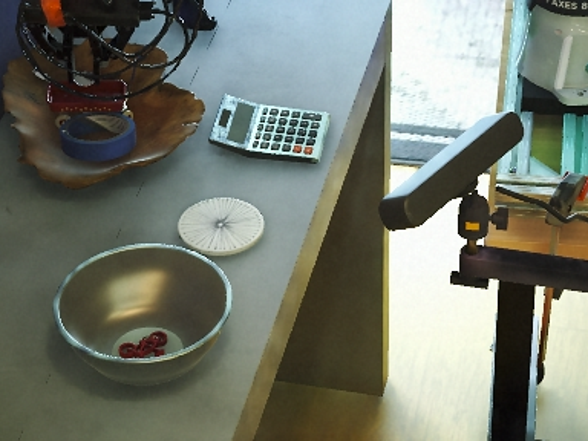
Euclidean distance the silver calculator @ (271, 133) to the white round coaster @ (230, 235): 0.20 m
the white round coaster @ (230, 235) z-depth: 2.24 m
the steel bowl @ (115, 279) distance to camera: 2.12 m
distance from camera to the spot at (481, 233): 1.63 m
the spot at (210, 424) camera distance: 2.00 m
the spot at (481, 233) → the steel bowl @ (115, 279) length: 0.61 m
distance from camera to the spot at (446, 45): 3.90 m
